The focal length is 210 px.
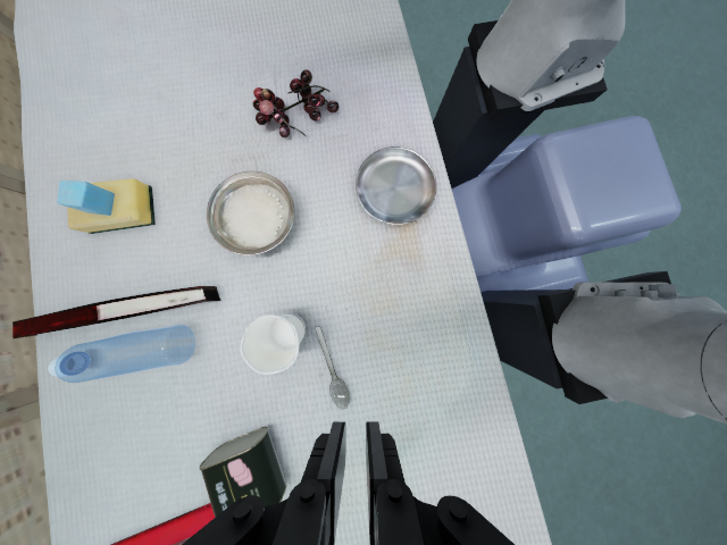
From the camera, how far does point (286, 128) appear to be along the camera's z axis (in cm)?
36.5

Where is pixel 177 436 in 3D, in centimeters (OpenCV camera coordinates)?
(-29.4, 26.0, 33.4)

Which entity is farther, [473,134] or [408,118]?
[473,134]

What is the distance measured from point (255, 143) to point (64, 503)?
2.117ft

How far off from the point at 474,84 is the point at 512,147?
0.476 m

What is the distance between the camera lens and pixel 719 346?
7.64 inches

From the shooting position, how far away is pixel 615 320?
0.907ft

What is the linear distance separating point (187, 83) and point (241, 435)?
24.53 inches

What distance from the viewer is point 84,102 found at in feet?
1.257

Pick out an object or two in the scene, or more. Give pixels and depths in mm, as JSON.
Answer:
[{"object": "light blue cube", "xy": [94, 196], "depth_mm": 313}, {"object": "steel plate", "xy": [391, 184], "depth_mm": 375}, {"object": "clear blue plastic bottle", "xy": [117, 349], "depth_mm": 291}, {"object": "paper cup", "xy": [277, 350], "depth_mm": 327}, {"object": "yellow sponge", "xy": [140, 214], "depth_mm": 342}]

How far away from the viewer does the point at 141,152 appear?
37.6cm

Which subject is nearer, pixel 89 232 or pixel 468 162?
pixel 89 232

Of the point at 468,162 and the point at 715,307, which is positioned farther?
the point at 468,162

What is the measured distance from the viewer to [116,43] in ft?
1.294

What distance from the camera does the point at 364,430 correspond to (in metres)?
0.338

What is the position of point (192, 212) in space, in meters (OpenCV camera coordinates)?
(-0.297, -0.104, 0.367)

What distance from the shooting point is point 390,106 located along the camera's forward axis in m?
0.389

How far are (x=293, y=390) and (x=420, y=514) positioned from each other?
324 millimetres
